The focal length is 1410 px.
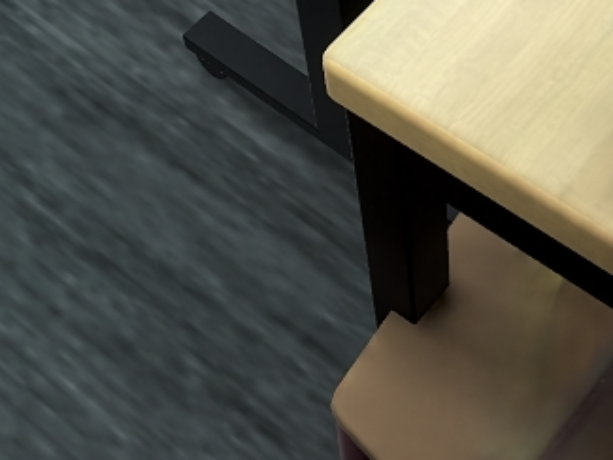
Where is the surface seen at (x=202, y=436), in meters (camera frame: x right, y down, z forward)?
(-0.134, 0.267, 1.821)

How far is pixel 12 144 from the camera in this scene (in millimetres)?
2085

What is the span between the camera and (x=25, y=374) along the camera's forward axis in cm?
189.3

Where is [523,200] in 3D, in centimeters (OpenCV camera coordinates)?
(13.2, -1.8, 85.5)

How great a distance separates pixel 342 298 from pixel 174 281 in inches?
9.19

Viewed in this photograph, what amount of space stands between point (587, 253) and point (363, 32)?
205 millimetres

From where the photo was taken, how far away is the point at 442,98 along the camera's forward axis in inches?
34.55

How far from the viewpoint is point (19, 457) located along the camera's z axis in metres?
1.833

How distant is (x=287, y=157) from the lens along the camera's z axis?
2.025 meters

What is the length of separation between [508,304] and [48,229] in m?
0.993

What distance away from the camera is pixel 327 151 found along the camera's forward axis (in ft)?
6.639

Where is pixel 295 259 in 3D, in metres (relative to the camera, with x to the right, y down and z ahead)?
(-0.015, 0.040, 1.940)

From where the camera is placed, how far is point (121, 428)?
6.030 feet

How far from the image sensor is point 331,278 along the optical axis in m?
1.919

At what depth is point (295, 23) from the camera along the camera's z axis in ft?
7.042
